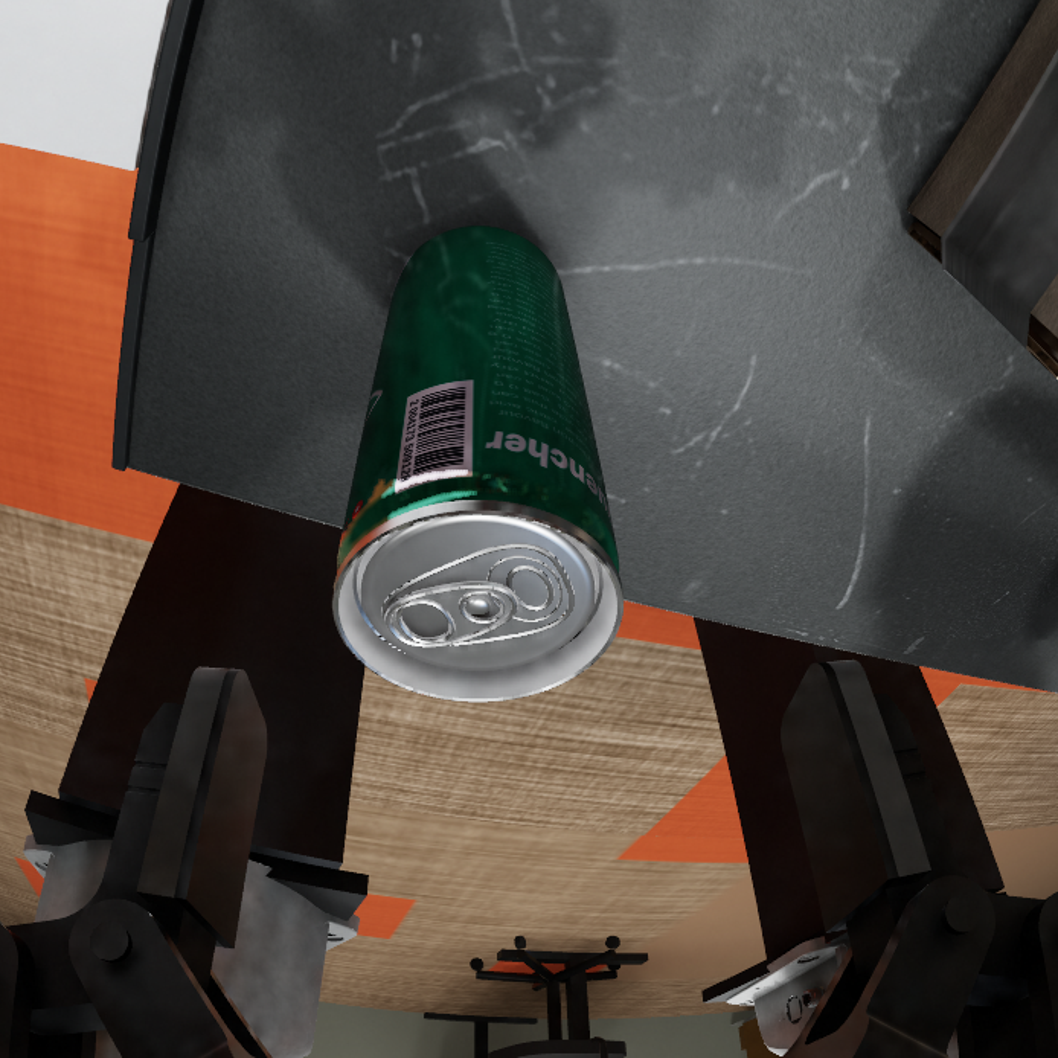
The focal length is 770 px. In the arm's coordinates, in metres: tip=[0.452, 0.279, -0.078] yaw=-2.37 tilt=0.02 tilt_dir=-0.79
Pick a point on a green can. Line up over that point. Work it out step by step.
Green can: pixel (490, 363)
Going straight down, the gripper lands at: (525, 579)
Gap right in the picture ≈ -0.006 m
Gap up in the picture ≈ 0.020 m
Picture right, in the arm's axes = (cos(yaw), sin(yaw)) = (cos(-2.37), sin(-2.37)) = (-0.717, -0.697)
Picture up, in the arm's axes = (-sin(yaw), cos(yaw)) = (0.697, -0.717)
Move = gap right × picture right + gap up × picture up = -0.006 × (-0.717, -0.697) + 0.020 × (0.697, -0.717) = (0.018, -0.010) m
Target = tip + move = (0.452, 0.279) + (0.018, -0.010) = (0.470, 0.269) m
Distance to move = √(0.018² + (-0.010)²) = 0.021 m
Lined up already (within 0.02 m)? 0.021 ≥ 0.02, so no
